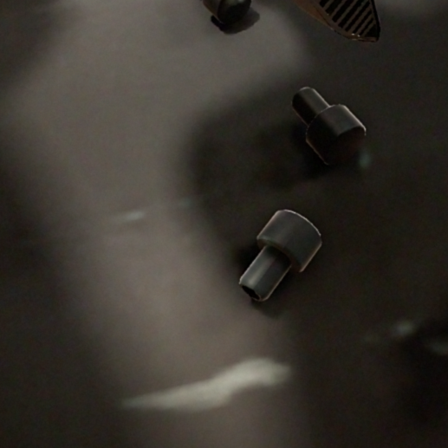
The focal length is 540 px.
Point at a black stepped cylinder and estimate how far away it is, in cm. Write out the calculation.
Pixel: (337, 141)
Edge pixels: (297, 92), (353, 154)
Size in the image = √((353 − 297)² + (154 − 92)²) = 84 px
Actual size ≈ 3.4 cm
Distance from the camera = focal length × actual size / size in the image = 540 × 3.4 / 84 = 21.9 cm
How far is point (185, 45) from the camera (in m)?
0.256
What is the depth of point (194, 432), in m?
0.180
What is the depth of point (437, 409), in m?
0.176
